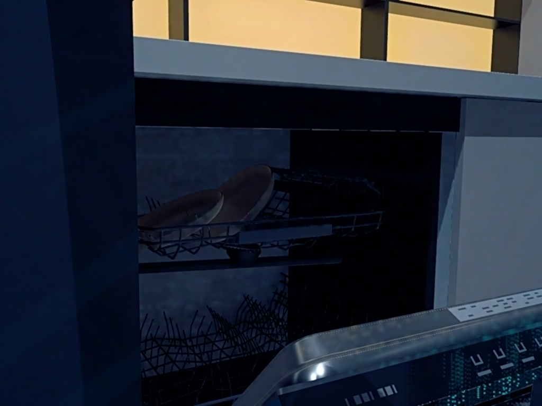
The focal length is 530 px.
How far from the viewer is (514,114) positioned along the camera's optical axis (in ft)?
3.160

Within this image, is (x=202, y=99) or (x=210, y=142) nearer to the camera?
(x=202, y=99)

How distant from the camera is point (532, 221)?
3.362 feet

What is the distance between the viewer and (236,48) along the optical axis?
665 mm

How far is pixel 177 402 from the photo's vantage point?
3.755 feet

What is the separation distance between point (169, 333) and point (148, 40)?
846 mm

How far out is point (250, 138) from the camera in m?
1.326

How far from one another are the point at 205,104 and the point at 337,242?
0.627 metres

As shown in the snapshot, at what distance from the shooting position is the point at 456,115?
2.980 ft

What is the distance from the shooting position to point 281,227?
0.899 meters

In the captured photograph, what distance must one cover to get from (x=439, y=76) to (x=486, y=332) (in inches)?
21.05

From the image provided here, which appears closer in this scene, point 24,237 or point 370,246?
point 24,237

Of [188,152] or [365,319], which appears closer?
[365,319]

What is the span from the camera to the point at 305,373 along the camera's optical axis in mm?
338

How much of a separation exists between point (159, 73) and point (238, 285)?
0.825 m

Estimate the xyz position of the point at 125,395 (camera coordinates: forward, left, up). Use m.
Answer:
(0.356, 0.098, -0.130)

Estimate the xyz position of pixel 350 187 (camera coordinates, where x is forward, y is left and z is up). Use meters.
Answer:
(1.128, -0.170, 0.032)
